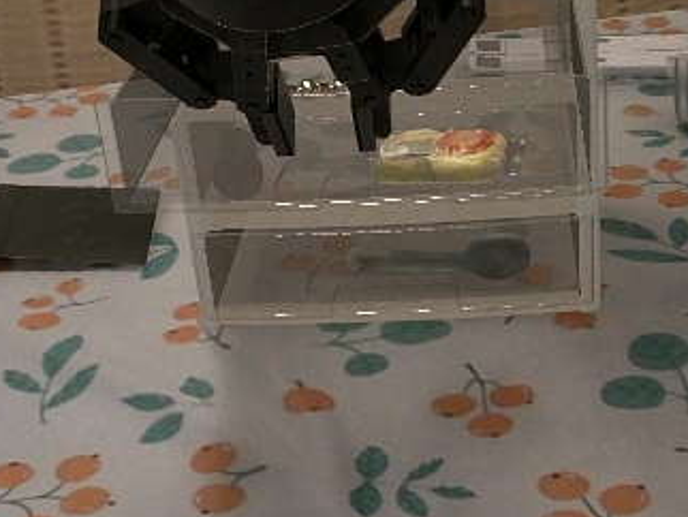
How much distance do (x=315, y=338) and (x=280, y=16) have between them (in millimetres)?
358

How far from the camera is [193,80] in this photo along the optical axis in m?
0.516

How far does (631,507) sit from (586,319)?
16.1cm

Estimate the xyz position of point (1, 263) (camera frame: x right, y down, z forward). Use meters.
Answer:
(-0.208, 0.003, 0.888)

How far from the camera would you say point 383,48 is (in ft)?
1.727

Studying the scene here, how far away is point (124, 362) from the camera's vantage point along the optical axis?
0.771 metres

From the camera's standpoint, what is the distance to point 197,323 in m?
0.800

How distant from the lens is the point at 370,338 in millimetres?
768

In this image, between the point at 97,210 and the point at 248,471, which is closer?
the point at 248,471

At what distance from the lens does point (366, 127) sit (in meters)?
0.548

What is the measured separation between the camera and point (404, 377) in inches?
28.78

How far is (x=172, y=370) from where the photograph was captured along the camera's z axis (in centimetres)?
75.9

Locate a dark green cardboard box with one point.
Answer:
(71, 218)

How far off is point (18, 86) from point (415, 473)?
2.378 feet

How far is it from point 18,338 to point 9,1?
50.6 centimetres

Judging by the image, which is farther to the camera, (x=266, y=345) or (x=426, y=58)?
(x=266, y=345)

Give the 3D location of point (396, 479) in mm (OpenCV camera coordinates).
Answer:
(24, 101, 656)

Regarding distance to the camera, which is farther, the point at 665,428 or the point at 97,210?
the point at 97,210
